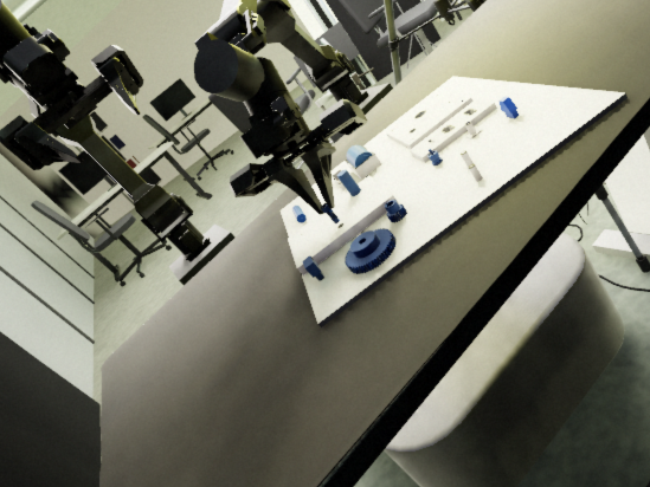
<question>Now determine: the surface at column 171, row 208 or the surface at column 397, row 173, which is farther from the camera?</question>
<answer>The surface at column 171, row 208</answer>
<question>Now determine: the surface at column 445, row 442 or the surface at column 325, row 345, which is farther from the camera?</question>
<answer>The surface at column 445, row 442</answer>
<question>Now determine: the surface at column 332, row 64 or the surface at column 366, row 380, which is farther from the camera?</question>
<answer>The surface at column 332, row 64</answer>
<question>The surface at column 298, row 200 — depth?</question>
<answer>81.2 cm</answer>
